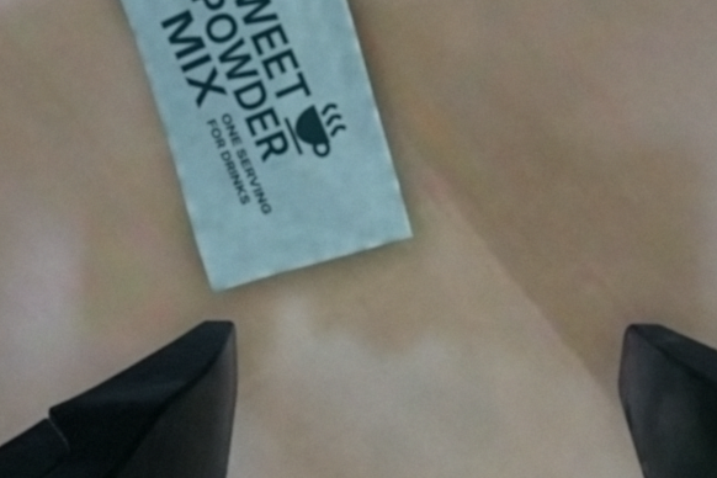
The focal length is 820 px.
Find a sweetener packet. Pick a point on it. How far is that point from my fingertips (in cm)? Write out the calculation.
Where the fingertips would meet: pixel (439, 361), depth ≈ 10.8 cm
Sweetener packet: pixel (235, 95), depth ≈ 12.6 cm
Ahead = object depth - fingertip depth = 12.6 - 10.8 = 1.8 cm
Right of the fingertips ≈ -2.9 cm
Down from the fingertips ≈ -3.7 cm
Straight-line distance = √(ahead² + right² + down²) = √(1.8² + (-2.9)² + (-3.7)²) = 5.0 cm
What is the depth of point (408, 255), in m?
0.132
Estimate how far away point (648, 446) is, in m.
0.097
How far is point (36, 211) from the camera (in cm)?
13.2
